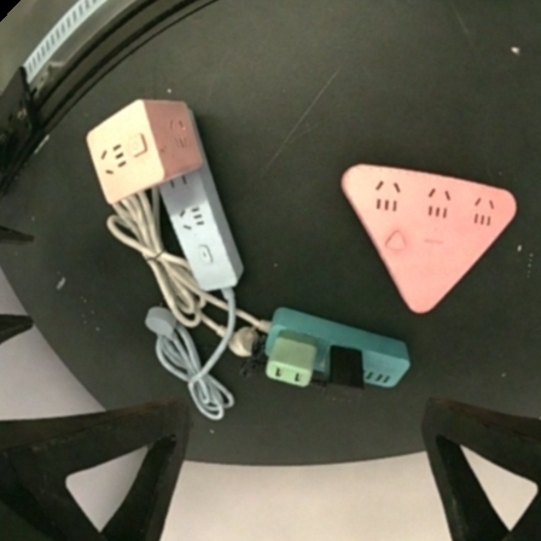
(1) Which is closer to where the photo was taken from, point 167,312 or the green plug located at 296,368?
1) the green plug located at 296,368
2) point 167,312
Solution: 1
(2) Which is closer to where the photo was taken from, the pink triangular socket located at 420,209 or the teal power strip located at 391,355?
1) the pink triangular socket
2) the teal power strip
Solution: 1
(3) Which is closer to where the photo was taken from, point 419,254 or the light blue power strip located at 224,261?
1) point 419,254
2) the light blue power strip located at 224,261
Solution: 1
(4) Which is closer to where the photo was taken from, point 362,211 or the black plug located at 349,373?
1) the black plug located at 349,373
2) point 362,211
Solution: 2
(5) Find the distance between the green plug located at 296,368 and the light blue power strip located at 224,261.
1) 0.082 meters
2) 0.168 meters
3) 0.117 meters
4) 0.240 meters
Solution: 3
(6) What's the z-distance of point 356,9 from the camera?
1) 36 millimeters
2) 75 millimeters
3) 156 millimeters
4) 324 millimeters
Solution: 3
